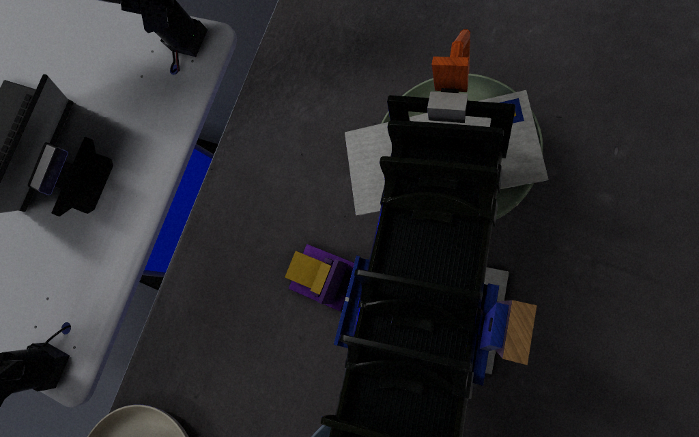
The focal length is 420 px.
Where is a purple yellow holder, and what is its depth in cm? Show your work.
Location: (332, 270)
Edge pixels: (311, 298), (329, 252)
Apparent span = sqrt((329 - 311)^2 + (298 - 252)^2) = 49 px
Actual span: about 7.0 cm
Distance = focal length * actual span / apparent span = 420 * 7.0 / 49 = 60.0 cm
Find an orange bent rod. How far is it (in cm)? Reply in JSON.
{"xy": [452, 69], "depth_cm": 36.2}
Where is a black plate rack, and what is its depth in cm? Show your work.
Location: (405, 321)
Edge pixels: (368, 262), (484, 279)
Apparent span = sqrt((484 - 368)^2 + (279 - 262)^2) = 117 px
Actual span: about 10.9 cm
Distance = focal length * actual span / apparent span = 420 * 10.9 / 117 = 39.1 cm
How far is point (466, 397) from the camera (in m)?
0.357
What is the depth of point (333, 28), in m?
0.690
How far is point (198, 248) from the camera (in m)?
0.670
